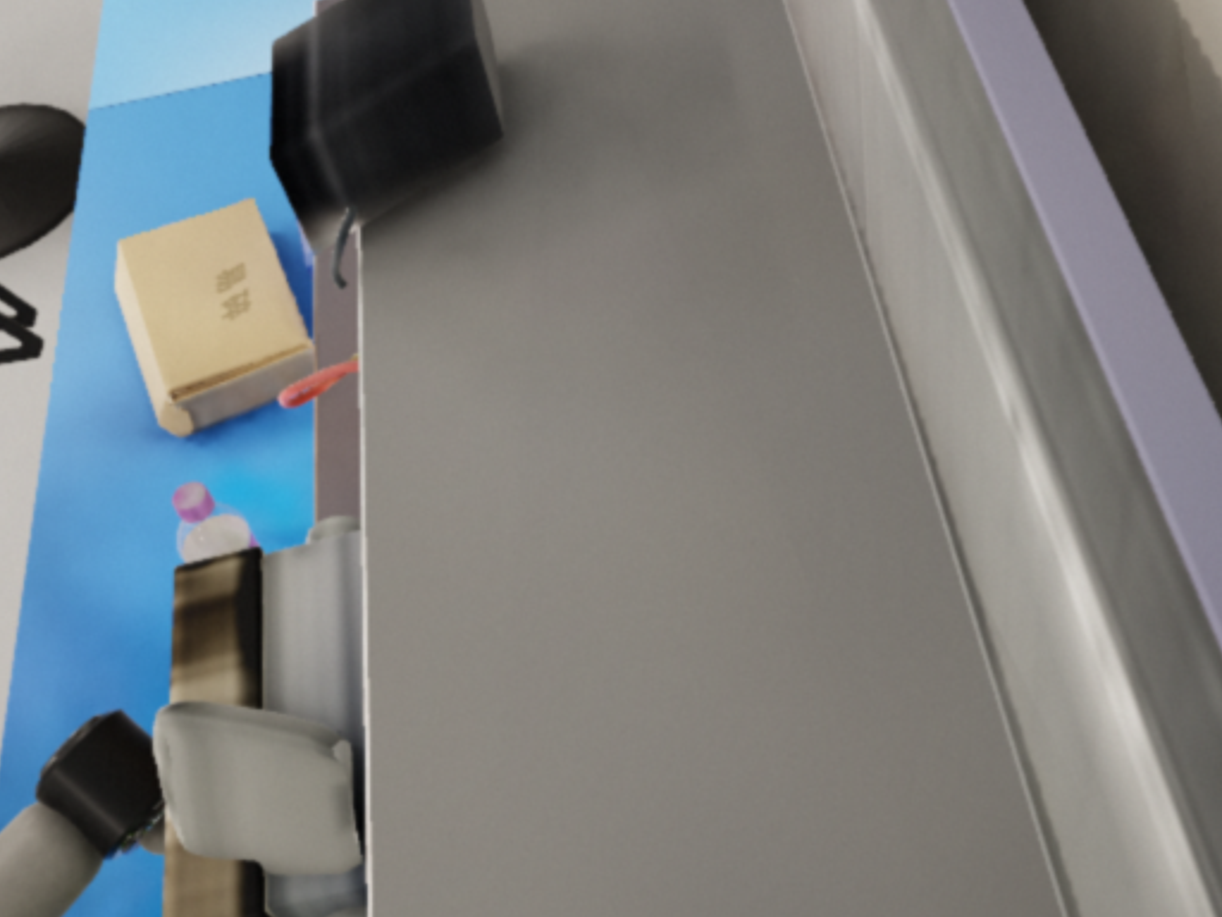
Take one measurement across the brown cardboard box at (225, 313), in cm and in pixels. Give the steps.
True span ≈ 18.2 cm
Edges: (133, 344), (293, 291)
Apparent span = √((293 - 133)² + (344 - 291)²) = 169 px
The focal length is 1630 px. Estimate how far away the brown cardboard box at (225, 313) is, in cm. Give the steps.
Distance = focal length × true span / apparent span = 1630 × 18.2 / 169 = 175.5 cm
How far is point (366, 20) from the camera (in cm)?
77.9
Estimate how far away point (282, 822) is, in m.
0.726
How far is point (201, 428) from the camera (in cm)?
166.4
